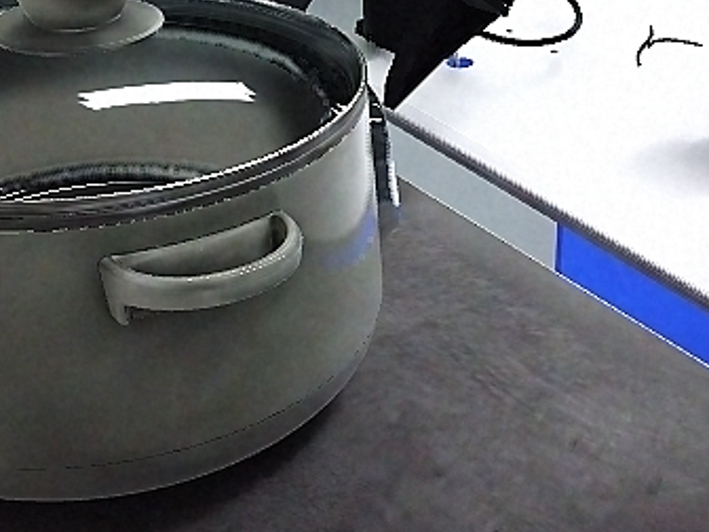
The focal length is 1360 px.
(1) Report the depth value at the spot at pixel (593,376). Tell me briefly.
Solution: It's about 0.619m away.
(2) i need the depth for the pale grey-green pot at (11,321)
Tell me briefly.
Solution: It's roughly 0.482m from the lens.
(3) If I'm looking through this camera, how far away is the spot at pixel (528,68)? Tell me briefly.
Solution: That's 0.924m.
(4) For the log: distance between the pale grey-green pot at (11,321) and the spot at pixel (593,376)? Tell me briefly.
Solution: Best guess: 0.267m.
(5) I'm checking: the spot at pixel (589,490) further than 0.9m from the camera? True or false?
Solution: False
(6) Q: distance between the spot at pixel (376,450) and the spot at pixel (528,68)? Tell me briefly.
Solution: My estimate is 0.423m.
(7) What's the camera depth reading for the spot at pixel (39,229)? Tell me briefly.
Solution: That's 0.467m.
